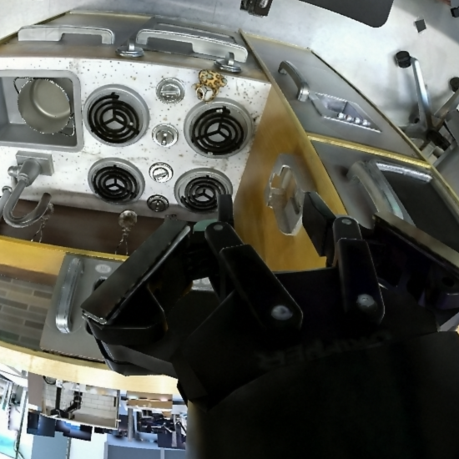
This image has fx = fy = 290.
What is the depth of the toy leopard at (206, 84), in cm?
51.0
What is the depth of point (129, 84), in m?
0.497
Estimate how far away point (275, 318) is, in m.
0.070
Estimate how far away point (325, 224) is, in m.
0.133
